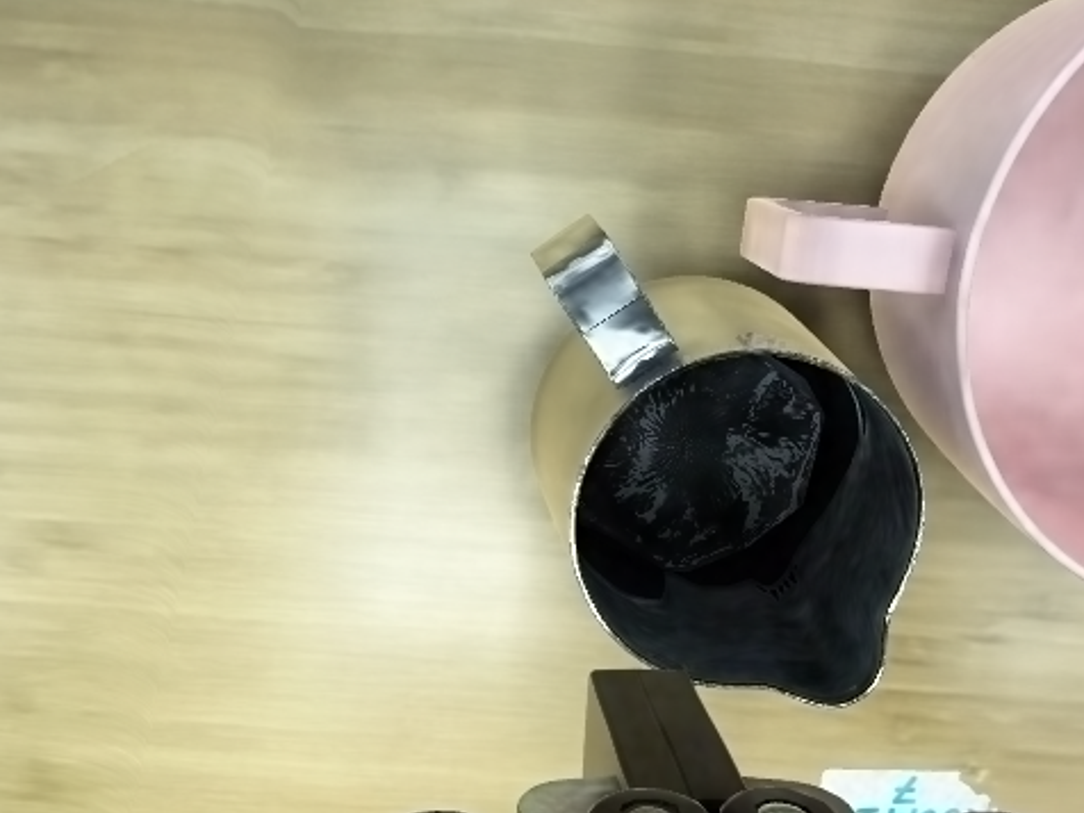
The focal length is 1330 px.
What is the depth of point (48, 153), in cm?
31.1
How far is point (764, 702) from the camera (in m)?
0.360
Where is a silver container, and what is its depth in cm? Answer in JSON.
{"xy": [691, 388], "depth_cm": 32.4}
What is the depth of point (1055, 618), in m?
0.352
